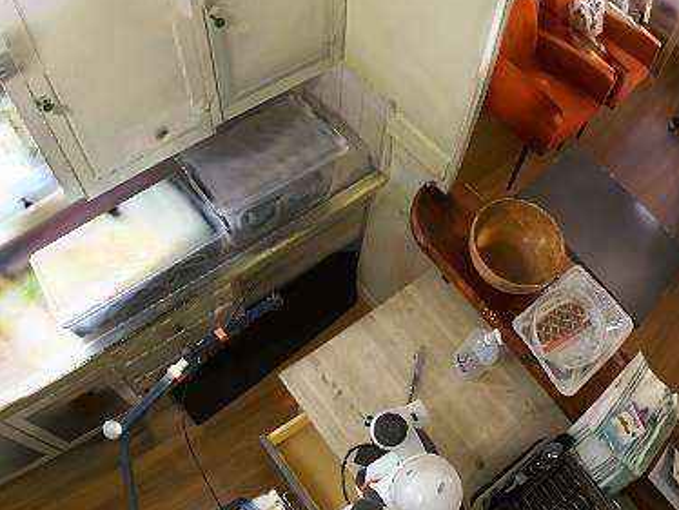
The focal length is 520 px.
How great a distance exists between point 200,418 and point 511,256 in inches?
57.37

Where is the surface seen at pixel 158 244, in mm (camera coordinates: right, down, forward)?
(-530, -30, 1453)

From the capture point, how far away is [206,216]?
1.514 metres

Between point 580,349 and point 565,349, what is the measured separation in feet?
0.161

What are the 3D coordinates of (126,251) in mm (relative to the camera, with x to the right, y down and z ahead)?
(-627, -7, 1430)

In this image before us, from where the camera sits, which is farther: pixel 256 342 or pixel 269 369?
pixel 269 369

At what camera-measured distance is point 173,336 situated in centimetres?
168.9

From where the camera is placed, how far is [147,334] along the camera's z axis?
1.552m

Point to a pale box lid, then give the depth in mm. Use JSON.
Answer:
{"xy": [97, 264], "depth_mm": 1399}

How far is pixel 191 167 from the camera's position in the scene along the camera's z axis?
1.437m

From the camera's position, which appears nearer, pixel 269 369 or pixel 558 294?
pixel 558 294

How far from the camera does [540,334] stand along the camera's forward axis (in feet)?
4.333

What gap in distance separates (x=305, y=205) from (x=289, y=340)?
775 mm

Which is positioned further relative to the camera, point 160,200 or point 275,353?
point 275,353

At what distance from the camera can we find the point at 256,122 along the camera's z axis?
1543mm

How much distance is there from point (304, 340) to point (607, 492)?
1.506 meters

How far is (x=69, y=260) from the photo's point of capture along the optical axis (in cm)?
139.5

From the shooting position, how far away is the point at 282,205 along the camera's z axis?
1.564 m

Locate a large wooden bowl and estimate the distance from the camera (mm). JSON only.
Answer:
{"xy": [518, 249], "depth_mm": 1470}
